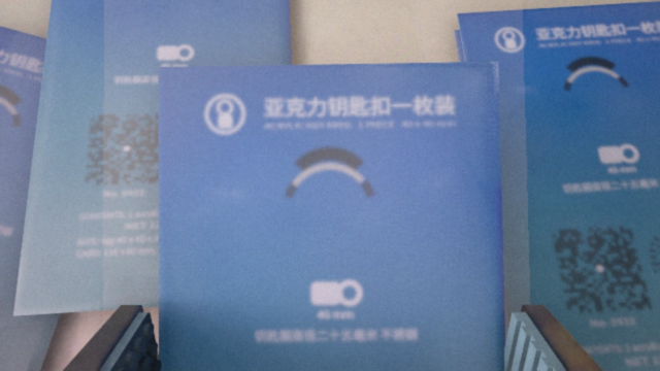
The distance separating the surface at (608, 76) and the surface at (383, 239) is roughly 9.7 centimeters.
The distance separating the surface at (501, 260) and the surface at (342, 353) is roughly 4.3 centimeters.
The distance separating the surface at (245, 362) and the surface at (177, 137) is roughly 5.5 centimeters.
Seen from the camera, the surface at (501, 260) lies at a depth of 9.1 centimeters.
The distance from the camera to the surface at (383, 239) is 9.2 centimeters.
